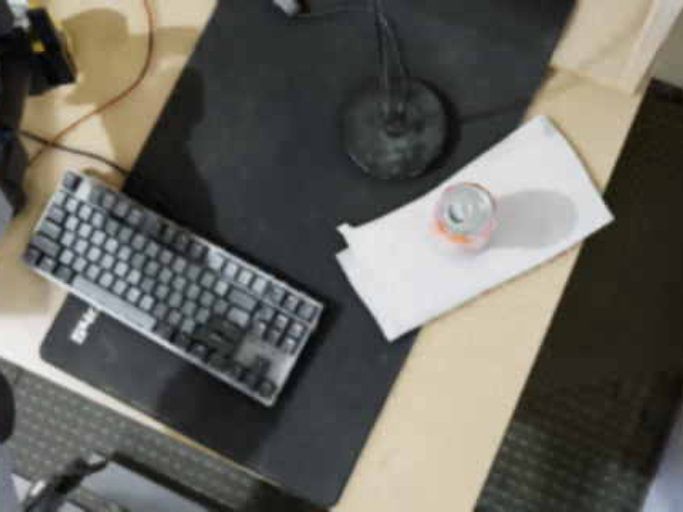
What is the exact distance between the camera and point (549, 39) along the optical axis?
1.12 meters

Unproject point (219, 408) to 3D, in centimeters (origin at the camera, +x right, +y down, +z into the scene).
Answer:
(-14.2, 17.9, 113.1)

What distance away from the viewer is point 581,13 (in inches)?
44.55

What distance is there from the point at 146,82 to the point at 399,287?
1.336ft

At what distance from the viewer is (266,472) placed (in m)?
1.11

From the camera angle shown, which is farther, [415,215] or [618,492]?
[618,492]

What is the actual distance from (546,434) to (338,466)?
0.84 meters

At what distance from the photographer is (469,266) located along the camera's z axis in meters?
1.11

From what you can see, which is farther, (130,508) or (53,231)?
(130,508)

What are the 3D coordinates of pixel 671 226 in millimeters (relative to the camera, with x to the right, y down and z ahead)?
(636, -57, 1875)

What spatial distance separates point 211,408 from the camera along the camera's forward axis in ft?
3.72

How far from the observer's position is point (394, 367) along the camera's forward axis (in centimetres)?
111.5

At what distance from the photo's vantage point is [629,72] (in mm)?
1065

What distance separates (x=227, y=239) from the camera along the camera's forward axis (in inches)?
45.62

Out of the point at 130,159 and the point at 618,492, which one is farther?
the point at 618,492

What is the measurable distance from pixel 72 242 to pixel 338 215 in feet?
1.04

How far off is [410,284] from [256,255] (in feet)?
0.61
